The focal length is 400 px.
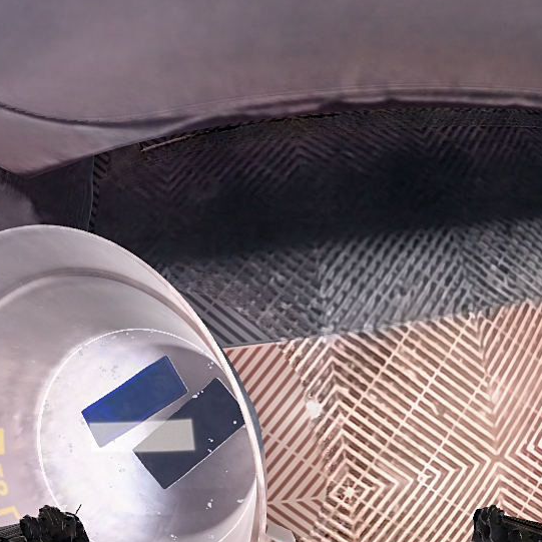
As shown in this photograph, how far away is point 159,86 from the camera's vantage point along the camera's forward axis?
223 mm

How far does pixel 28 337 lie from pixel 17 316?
0.039 metres

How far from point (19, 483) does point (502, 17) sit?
574 mm

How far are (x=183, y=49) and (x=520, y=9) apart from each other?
20.1cm

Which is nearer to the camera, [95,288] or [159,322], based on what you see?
[95,288]

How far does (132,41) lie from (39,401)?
39.3cm

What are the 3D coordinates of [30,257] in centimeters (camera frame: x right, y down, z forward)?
(-18.0, -1.1, 25.9)

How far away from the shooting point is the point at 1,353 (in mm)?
316

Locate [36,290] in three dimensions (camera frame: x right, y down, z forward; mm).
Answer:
(-197, 15, 294)

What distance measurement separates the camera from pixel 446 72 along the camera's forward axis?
23.2cm

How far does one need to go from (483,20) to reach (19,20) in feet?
0.842

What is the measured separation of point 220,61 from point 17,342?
0.313m

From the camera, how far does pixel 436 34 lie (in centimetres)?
19.5

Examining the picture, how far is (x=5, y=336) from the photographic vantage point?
311 millimetres

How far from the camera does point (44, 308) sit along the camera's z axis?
321mm

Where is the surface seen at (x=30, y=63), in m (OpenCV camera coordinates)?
(-0.135, -0.117, 0.173)

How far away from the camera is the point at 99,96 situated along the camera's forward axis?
219 millimetres

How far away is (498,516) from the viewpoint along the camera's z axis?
5.5cm

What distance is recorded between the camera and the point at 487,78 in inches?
9.28
